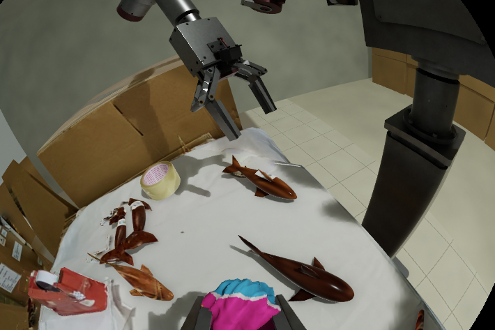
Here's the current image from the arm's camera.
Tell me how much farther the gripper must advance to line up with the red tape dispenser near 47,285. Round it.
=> 14 centimetres along the approach axis.
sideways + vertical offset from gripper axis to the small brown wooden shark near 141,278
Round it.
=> The sideways and vertical offset from the gripper's axis to the small brown wooden shark near 141,278 is 16 centimetres left and 7 centimetres down.
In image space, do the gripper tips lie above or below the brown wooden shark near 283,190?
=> The gripper tips appear below the brown wooden shark near 283,190 in the shot.
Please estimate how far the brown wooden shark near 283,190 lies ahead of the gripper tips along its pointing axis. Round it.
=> Roughly 23 centimetres ahead of the tips.
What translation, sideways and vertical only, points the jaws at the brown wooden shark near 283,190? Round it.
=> Go 9 centimetres right and 9 centimetres up.
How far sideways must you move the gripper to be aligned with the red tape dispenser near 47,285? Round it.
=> It's 40 centimetres left.
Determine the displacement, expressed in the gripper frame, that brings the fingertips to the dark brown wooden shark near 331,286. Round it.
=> The gripper should go 12 centimetres right, 4 centimetres down and 9 centimetres forward.
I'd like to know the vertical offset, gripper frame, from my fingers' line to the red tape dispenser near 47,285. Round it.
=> About 14 centimetres down.
